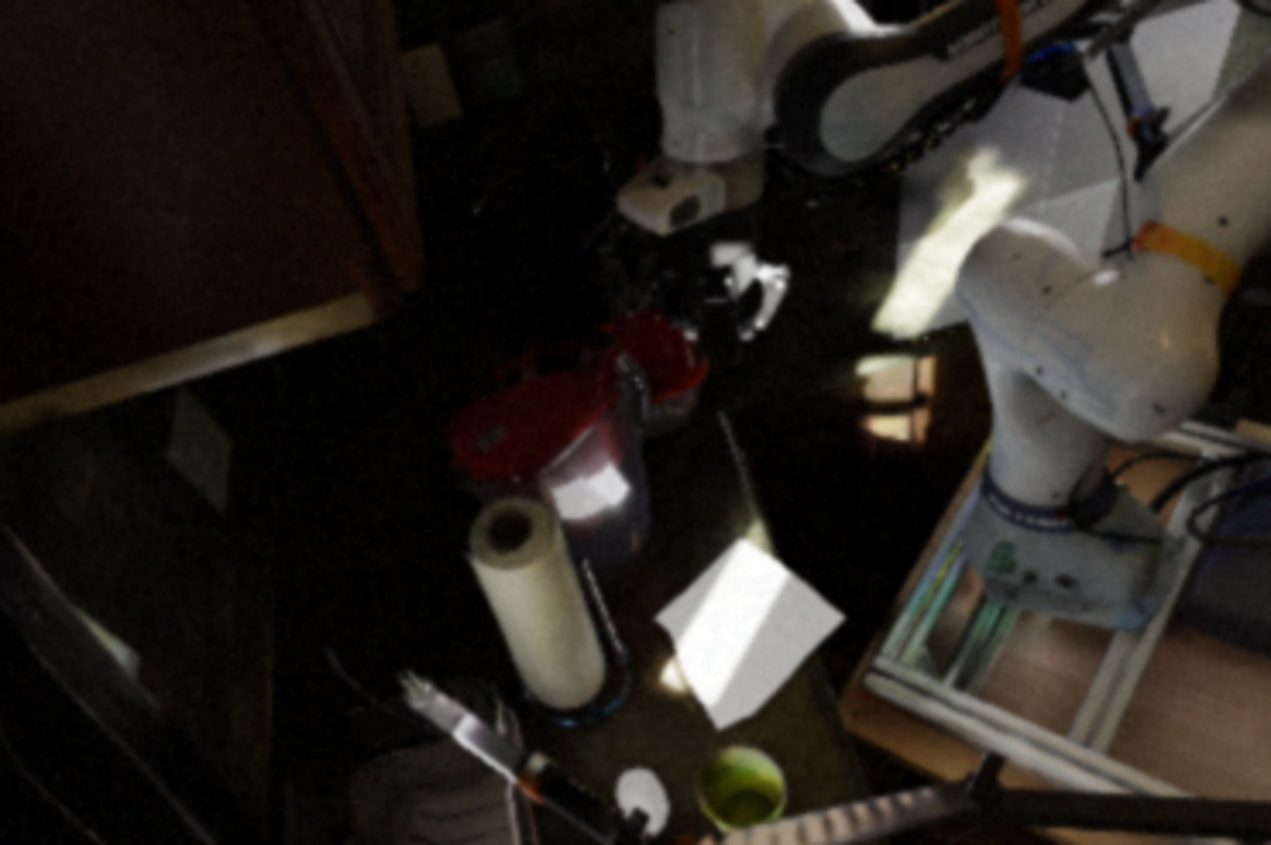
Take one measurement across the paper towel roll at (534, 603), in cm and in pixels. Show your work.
Actual size ≈ 8.6 cm
Edges: (494, 617), (580, 589)
Size in the image = √((580 − 494)² + (617 − 589)²) = 90 px
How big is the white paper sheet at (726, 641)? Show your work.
Actual size ≈ 17.0 cm
Edges: (689, 679), (793, 575)
Size in the image = √((793 − 689)² + (679 − 575)²) = 147 px
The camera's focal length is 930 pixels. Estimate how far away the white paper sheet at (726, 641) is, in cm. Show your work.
Depth = focal length × actual size / size in the image = 930 × 17.0 / 147 = 107.6 cm
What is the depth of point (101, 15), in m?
0.491
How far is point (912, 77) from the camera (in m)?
0.669
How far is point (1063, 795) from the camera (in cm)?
59.4
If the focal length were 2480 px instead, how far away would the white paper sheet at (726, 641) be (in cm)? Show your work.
Depth = focal length × actual size / size in the image = 2480 × 17.0 / 147 = 286.8 cm
